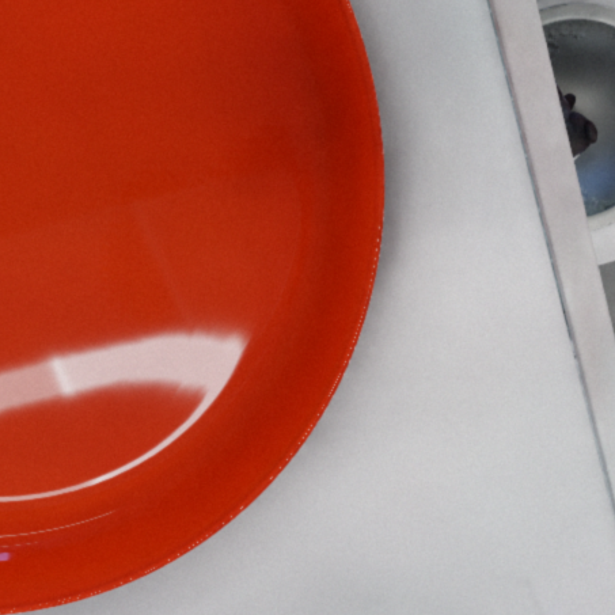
What's the camera's distance to the surface at (11, 181)?
1) 15.0 cm
2) 21.8 cm
3) 31.8 cm
4) 46.2 cm
1)
Report the depth value at the surface at (131, 383).
1) 16.3 cm
2) 27.7 cm
1)
depth of the surface at (312, 592)
1) 18.0 cm
2) 10.3 cm
1)
Tell me how far into the scene the surface at (407, 504) sits, measured from the camera.
1) 17.3 cm
2) 4.8 cm
3) 9.2 cm
1)
Find the depth of the surface at (388, 64).
1) 38.3 cm
2) 61.7 cm
3) 14.7 cm
4) 23.7 cm
3)
Find the real distance, not the image one, between the surface at (131, 383) and the surface at (312, 592).
1) 24.1 cm
2) 6.8 cm
3) 12.8 cm
2)
10 cm — is the surface at (88, 337) closer than that to the camera?
1) Yes
2) No
2)
